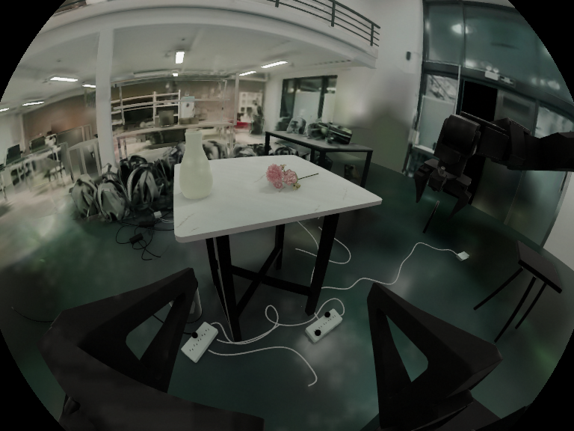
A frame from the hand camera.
Prompt: I'm checking: the vase seen at (199, 176) further than 80 centimeters from the camera? (yes/no)
Response: No

Prompt: From the viewpoint of this shot, is the white power strip seen at (199, 345) under 36 centimeters away? (yes/no)
Response: No

Prompt: How far is the vase seen at (199, 176) away from the point at (203, 196)?
Response: ~6.8 centimeters

Prompt: Depth check: which is nearer the camera, the point at (203, 196) or the point at (185, 295)?
Response: The point at (185, 295) sits closer.

